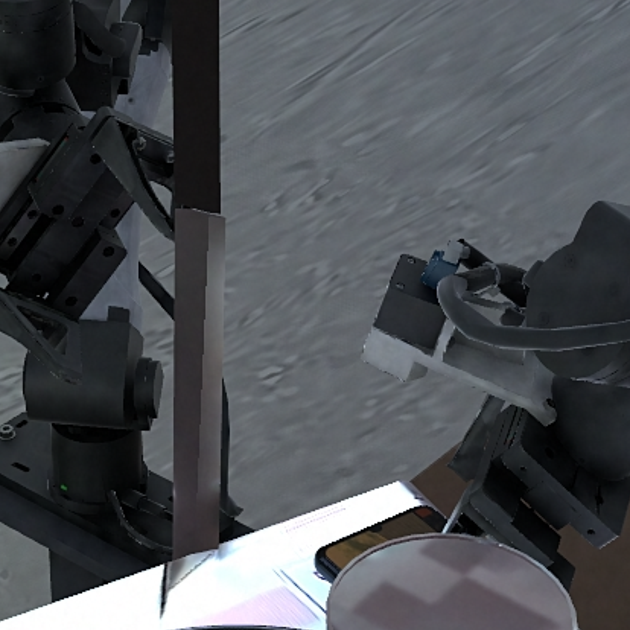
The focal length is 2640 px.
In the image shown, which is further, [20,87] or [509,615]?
[20,87]

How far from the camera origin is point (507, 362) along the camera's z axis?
1185 millimetres

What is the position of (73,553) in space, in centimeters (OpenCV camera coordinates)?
(-16.4, 16.2, 179.1)

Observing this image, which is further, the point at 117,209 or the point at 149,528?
the point at 149,528

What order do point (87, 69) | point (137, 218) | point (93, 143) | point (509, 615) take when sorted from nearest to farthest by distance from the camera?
point (509, 615)
point (93, 143)
point (87, 69)
point (137, 218)

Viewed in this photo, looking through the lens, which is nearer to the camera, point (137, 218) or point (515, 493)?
point (515, 493)

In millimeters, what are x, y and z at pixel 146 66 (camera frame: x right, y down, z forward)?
(-113, -167, 1765)

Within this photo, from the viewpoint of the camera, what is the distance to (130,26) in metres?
1.547

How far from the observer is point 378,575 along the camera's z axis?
1041mm

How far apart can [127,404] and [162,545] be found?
0.096m

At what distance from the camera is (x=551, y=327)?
1093 millimetres

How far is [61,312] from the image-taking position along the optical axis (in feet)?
4.760

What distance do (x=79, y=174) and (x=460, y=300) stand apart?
1.170 ft

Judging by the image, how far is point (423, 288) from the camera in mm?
1173

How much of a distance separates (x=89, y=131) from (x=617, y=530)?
38.7 cm

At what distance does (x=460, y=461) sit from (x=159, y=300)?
1.854 feet

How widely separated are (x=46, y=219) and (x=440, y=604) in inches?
19.06

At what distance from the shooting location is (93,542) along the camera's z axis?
5.891 ft

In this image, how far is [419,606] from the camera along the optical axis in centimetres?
102.7

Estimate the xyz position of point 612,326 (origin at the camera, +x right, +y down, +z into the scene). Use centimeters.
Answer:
(11.6, 0.4, 103.0)

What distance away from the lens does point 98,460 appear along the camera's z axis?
5.850ft

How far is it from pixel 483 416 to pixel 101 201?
0.275 m

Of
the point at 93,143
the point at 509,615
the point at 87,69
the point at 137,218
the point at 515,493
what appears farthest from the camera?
the point at 137,218
